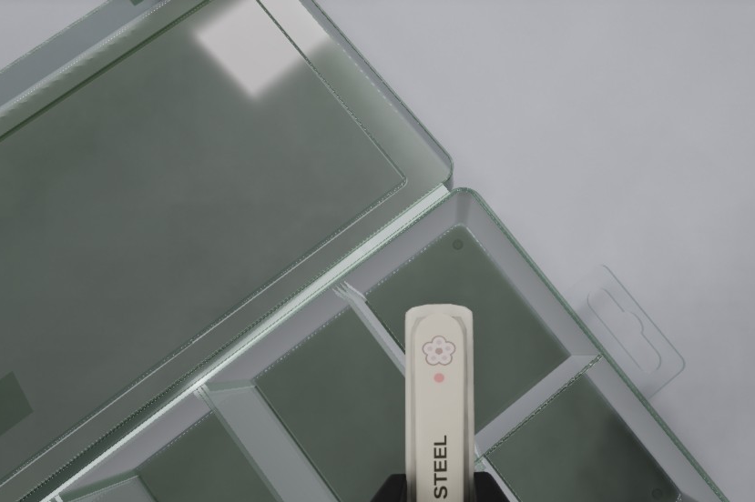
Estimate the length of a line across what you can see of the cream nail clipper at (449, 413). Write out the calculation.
Physical size ≈ 1.4 cm
Endpoints: (405, 413), (474, 413)
Size in pixels = 474 − 405 = 69 px
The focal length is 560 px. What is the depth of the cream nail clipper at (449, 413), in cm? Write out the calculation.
Distance from the camera = focal length × physical size / size in pixels = 560 × 1.4 / 69 = 11.4 cm
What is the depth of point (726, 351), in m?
0.205
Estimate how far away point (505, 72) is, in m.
0.219
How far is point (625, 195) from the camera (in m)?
0.213
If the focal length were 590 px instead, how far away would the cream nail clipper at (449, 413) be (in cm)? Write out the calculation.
Distance from the camera = focal length × physical size / size in pixels = 590 × 1.4 / 69 = 12.0 cm
